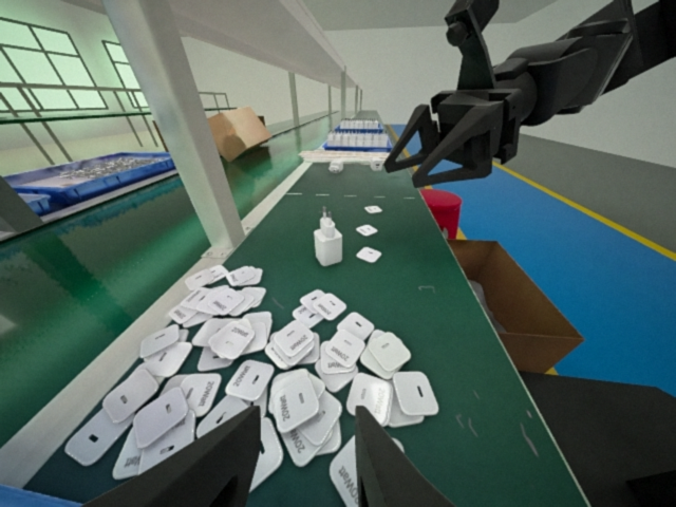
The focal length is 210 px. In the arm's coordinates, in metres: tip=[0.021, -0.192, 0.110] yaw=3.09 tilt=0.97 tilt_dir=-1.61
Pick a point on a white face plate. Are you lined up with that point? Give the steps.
White face plate: at (297, 375)
Where the gripper would land, going straight down: (324, 486)
Gap right in the image ≈ -0.026 m
Gap up in the image ≈ 0.063 m
Image right, in the arm's axes = (cos(yaw), sin(yaw)) = (cos(3.09), sin(3.09)) = (-0.999, 0.052)
Image up, in the arm's axes = (-sin(yaw), cos(yaw)) = (-0.052, -0.999)
Move = gap right × image right + gap up × image up = -0.026 × (-0.999, 0.052) + 0.063 × (-0.052, -0.999) = (0.023, -0.064) m
New position = tip + move = (0.021, -0.192) + (0.023, -0.064) = (0.044, -0.256) m
Length of the move = √(0.023² + (-0.064)²) = 0.068 m
Lined up (within 0.02 m)? 0.068 ≥ 0.02, so no
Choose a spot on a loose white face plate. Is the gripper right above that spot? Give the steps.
Loose white face plate: at (412, 407)
Where the gripper would land, going straight down: (324, 486)
Gap right in the image ≈ 0.065 m
Gap up in the image ≈ 0.040 m
Image right, in the arm's axes = (cos(yaw), sin(yaw)) = (cos(3.09), sin(3.09)) = (-0.999, 0.052)
Image up, in the arm's axes = (-sin(yaw), cos(yaw)) = (-0.052, -0.999)
Move = gap right × image right + gap up × image up = 0.065 × (-0.999, 0.052) + 0.040 × (-0.052, -0.999) = (-0.067, -0.037) m
New position = tip + move = (0.021, -0.192) + (-0.067, -0.037) = (-0.046, -0.229) m
Length of the move = √((-0.067)² + (-0.037)²) = 0.077 m
Lined up (within 0.02 m)? 0.077 ≥ 0.02, so no
